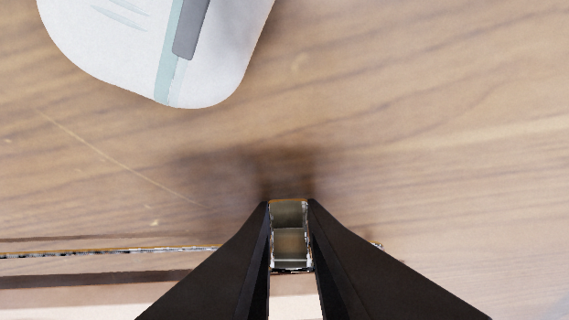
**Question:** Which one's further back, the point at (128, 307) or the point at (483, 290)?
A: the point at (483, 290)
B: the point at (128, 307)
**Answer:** A

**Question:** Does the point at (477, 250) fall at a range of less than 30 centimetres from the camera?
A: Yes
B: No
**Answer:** A

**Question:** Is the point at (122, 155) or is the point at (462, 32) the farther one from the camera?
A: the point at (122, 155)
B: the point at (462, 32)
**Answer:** A

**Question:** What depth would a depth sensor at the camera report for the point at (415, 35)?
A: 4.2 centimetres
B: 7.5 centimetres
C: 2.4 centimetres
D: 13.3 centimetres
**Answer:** B

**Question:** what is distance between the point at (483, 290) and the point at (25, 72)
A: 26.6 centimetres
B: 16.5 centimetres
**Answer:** A

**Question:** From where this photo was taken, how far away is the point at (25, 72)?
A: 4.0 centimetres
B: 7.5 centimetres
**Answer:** B

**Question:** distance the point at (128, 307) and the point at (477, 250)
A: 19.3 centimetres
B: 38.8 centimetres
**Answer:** A

